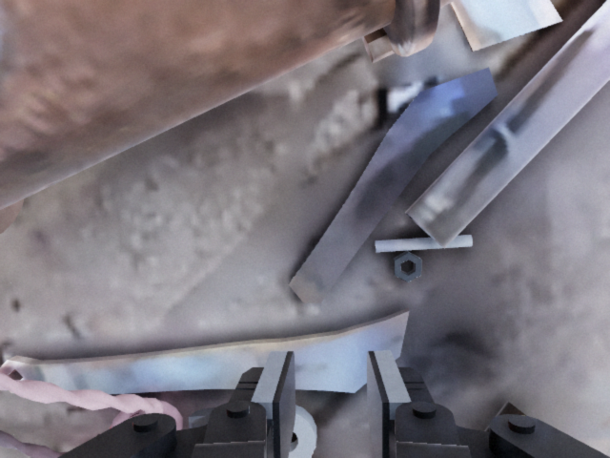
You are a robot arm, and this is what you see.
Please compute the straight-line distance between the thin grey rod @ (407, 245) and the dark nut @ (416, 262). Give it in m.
approx 0.010 m

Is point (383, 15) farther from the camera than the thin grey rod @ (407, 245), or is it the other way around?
That's the thin grey rod @ (407, 245).

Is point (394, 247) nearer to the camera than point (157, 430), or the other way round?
That's point (157, 430).

